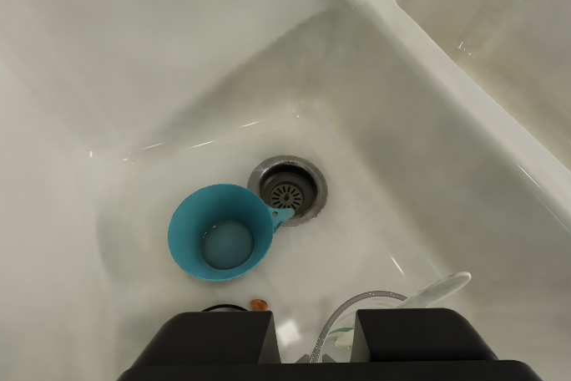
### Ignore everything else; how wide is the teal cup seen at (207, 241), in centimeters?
9.8 cm.

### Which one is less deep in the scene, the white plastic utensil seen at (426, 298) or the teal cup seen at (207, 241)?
The white plastic utensil.

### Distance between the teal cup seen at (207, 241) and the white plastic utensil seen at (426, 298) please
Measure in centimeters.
23.6 cm.

